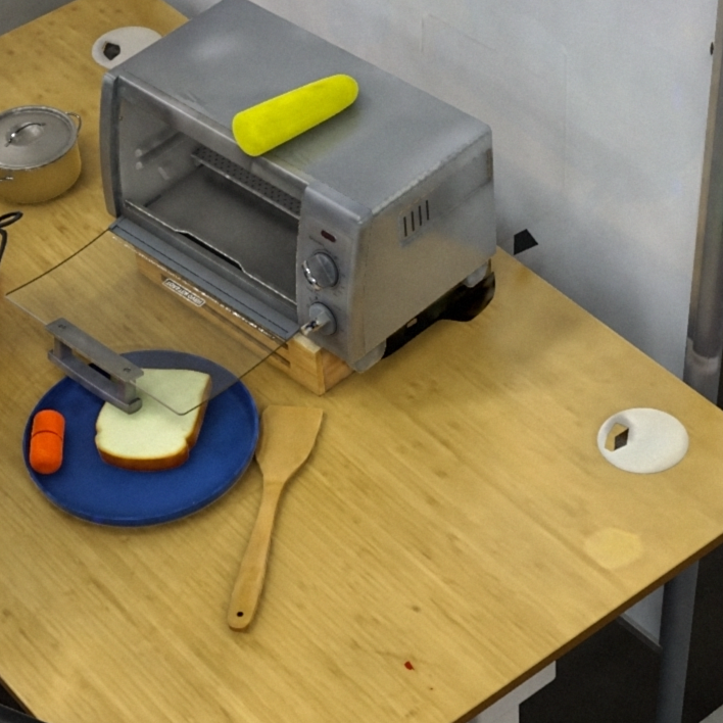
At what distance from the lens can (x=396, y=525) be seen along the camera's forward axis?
2221mm

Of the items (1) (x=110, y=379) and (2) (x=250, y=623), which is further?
(1) (x=110, y=379)

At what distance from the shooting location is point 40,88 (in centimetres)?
278.4

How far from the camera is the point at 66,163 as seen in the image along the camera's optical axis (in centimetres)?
260.8

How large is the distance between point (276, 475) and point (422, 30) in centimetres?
58.6

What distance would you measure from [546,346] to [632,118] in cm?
26.1

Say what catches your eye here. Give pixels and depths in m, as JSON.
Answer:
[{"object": "pot", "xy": [7, 187], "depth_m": 2.604}, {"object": "grey toaster oven", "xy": [370, 212], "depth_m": 2.190}, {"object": "yellow rounded block", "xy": [259, 126], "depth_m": 2.233}, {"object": "wooden spatula", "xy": [294, 447], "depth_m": 2.297}]

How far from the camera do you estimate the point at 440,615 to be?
2.13 meters

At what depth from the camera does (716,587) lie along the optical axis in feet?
10.58

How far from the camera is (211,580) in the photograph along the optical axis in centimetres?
218.4

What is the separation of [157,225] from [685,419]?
610 millimetres

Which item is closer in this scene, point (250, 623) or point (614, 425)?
point (250, 623)

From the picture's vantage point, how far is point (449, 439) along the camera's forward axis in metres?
2.30

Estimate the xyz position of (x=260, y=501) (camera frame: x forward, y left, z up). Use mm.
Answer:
(2256, 101, -142)

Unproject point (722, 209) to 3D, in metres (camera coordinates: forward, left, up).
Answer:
(2.245, -0.362, 0.152)

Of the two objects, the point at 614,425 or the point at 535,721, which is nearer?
the point at 614,425

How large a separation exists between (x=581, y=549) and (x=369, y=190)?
0.41 meters

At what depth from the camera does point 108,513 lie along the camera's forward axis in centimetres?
225.3
